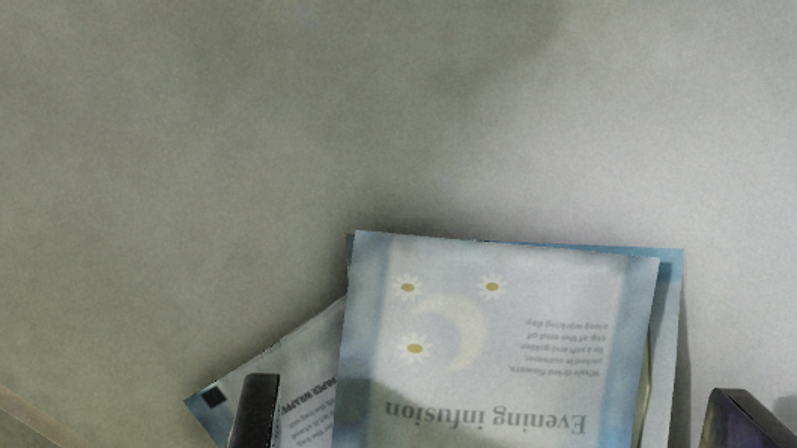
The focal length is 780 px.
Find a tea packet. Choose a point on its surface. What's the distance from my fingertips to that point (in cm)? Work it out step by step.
Where the fingertips would meet: pixel (482, 393), depth ≈ 17.2 cm
Tea packet: pixel (530, 352), depth ≈ 17.0 cm
Ahead = object depth - fingertip depth = 17.0 - 17.2 = -0.2 cm
Right of the fingertips ≈ 1.0 cm
Down from the fingertips ≈ -0.9 cm
Total distance = √(ahead² + right² + down²) = √((-0.2)² + 1.0² + (-0.9)²) = 1.4 cm
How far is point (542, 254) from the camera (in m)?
0.166
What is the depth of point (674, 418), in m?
0.191
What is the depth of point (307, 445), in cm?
18.4
